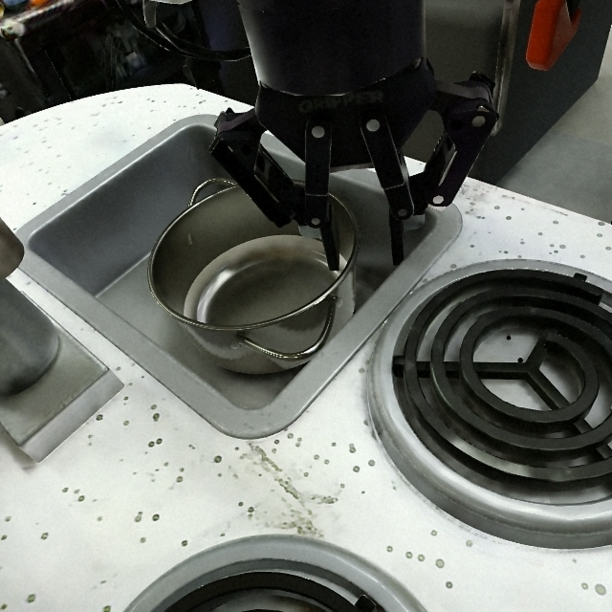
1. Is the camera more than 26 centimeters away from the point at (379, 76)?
No.
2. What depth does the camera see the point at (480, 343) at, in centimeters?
Maybe 23.8 centimeters.
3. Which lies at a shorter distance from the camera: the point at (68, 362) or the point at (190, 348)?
Pretty sure it's the point at (68, 362).
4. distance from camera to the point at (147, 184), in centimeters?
Around 41.1 centimeters.
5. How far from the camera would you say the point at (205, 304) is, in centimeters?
Roughly 38.3 centimeters from the viewpoint.
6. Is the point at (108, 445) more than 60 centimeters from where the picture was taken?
No.
